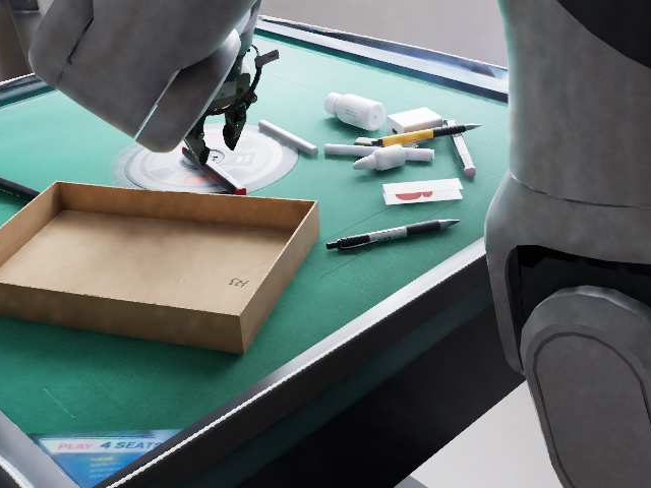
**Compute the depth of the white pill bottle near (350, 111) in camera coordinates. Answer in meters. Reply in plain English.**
The white pill bottle near (350, 111) sits about 1.148m away.

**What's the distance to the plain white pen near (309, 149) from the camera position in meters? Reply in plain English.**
Somewhere near 1.087m.

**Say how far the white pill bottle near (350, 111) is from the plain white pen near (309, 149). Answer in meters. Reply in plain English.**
Estimated: 0.101m.

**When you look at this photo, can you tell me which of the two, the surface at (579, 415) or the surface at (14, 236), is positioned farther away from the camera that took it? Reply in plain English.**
Farther: the surface at (14, 236)

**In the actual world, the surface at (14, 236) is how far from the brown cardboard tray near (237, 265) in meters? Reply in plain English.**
It comes to 0.248m.

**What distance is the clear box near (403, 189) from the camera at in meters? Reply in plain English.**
The depth is 0.967m.

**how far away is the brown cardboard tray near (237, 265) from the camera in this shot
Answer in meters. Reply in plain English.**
Estimated at 0.861m.

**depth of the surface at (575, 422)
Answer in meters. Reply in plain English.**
That's 0.637m.

